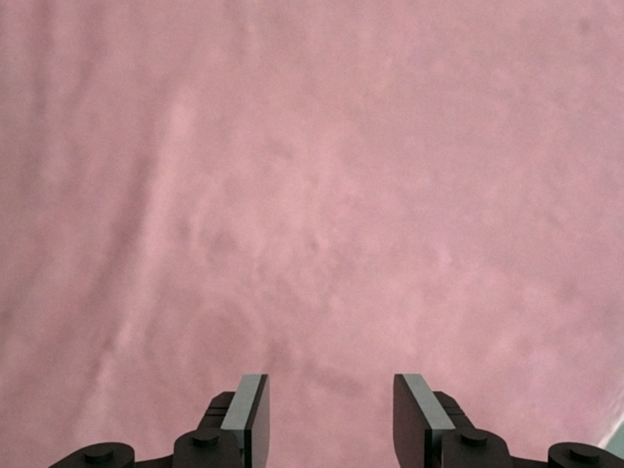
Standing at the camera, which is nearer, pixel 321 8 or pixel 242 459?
pixel 242 459

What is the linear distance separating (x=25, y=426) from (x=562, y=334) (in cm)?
31.9

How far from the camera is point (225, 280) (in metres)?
0.307

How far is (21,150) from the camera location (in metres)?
0.299

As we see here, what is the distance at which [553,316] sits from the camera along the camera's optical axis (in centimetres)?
31.2

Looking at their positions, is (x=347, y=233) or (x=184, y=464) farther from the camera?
(x=347, y=233)

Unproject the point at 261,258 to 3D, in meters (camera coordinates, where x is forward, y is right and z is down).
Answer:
(0.306, -0.029, 0.014)

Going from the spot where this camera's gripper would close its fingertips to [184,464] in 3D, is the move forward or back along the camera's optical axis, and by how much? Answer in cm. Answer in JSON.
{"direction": "back", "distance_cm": 4.8}

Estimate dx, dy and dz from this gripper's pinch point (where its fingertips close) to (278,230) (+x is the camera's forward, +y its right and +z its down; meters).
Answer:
(0.164, -0.025, -0.051)

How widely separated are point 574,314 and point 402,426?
0.726ft

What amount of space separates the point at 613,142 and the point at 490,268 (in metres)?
0.100

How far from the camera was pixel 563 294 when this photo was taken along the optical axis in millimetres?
312

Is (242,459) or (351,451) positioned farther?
(351,451)

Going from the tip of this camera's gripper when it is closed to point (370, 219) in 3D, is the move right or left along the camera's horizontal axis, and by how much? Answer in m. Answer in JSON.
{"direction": "right", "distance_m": 0.028}

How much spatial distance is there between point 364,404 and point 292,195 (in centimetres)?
13.0

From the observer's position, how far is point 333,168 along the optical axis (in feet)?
0.998

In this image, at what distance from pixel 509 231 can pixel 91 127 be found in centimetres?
24.6

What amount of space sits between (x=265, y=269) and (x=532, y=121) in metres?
0.175

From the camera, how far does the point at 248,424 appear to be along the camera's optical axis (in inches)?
4.41

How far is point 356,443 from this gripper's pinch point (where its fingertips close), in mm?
191

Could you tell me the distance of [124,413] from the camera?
312 mm

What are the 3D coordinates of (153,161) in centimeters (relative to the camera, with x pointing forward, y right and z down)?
(29.9, -8.9, -4.1)

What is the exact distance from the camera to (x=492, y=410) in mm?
314

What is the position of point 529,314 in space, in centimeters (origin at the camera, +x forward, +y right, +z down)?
(31.2, 12.8, 4.7)

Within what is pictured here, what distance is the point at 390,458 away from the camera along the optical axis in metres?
0.316
